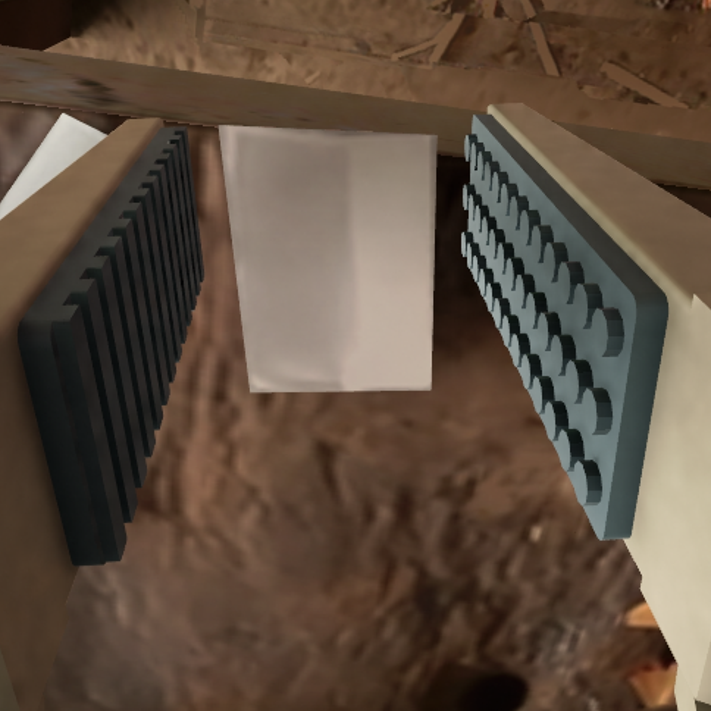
The distance between the lens and the point at (472, 316) is 12.3 centimeters.
The camera sees the point at (453, 149) at a depth of 11.4 centimeters.
Checking the point at (143, 313) against the point at (360, 651), the one with less depth is the point at (143, 313).
Seen from the camera, the point at (271, 647) lies at a depth of 15.5 centimeters.
Going straight from the point at (360, 651) to the point at (453, 149) covers 9.7 centimeters.
